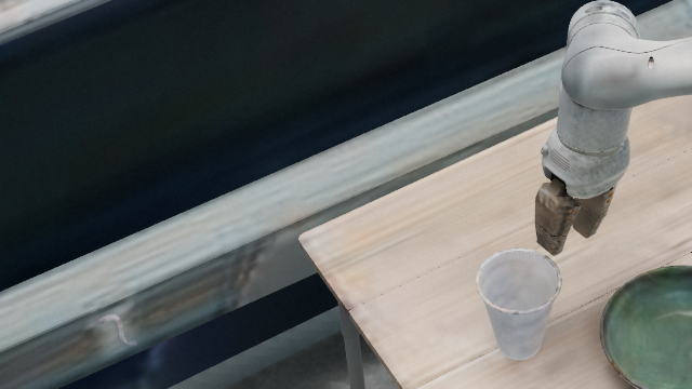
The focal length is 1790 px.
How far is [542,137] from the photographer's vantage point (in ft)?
8.067

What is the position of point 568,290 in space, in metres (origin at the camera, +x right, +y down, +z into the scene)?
(0.282, 0.122, 2.274)

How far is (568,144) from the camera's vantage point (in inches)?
78.65

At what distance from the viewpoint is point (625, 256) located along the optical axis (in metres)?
2.304

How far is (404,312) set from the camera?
2269mm

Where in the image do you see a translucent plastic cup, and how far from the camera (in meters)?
[523,292], 2.201 meters

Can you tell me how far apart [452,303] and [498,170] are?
238mm

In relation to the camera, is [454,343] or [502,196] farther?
[502,196]

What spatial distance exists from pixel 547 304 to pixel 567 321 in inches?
5.75

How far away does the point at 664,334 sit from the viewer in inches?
86.77

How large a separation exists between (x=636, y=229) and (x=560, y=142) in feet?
1.191

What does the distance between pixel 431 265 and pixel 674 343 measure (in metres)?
0.329

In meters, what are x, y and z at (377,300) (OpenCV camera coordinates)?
(0.041, 0.136, 2.286)

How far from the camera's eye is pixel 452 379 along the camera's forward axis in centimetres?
219.3

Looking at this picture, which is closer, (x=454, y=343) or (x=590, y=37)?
(x=590, y=37)

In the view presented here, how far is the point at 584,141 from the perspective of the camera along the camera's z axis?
1.982 m

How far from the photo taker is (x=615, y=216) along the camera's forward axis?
92.58 inches

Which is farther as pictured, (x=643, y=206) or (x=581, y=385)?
(x=643, y=206)
